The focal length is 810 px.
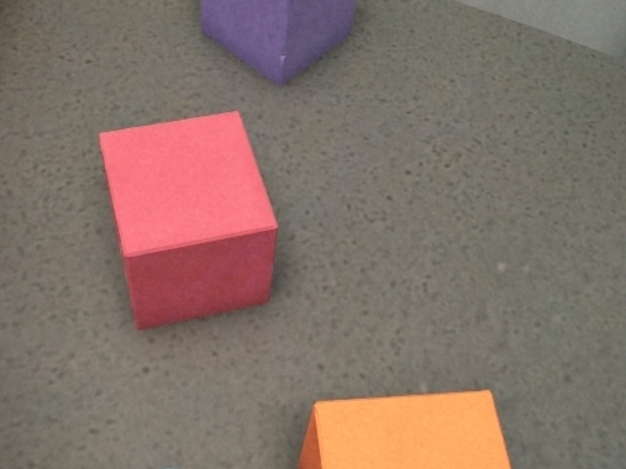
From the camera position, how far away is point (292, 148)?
0.382m

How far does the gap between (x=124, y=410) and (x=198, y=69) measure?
0.181 metres

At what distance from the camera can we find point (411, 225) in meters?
0.364

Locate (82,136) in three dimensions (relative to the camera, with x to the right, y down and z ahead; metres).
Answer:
(-0.107, -0.045, 0.374)

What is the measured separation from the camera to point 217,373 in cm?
31.4

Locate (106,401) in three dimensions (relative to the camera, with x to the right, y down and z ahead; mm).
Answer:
(-78, 63, 303)

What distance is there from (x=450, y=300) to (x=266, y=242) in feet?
0.305

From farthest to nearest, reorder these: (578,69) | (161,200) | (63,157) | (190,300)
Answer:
(578,69)
(63,157)
(190,300)
(161,200)

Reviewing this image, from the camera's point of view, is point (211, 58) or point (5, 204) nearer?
point (5, 204)

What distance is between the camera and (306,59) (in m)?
0.407

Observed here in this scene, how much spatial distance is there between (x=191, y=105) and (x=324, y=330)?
13.4 cm

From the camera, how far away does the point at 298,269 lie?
0.345 m

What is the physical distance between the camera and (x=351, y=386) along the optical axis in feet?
1.039

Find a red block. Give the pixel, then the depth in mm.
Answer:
(185, 190), 293 mm

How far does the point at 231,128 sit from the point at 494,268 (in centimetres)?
13.1

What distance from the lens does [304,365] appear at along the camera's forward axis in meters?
0.320

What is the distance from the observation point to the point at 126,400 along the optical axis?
30.4cm

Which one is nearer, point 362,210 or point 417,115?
point 362,210
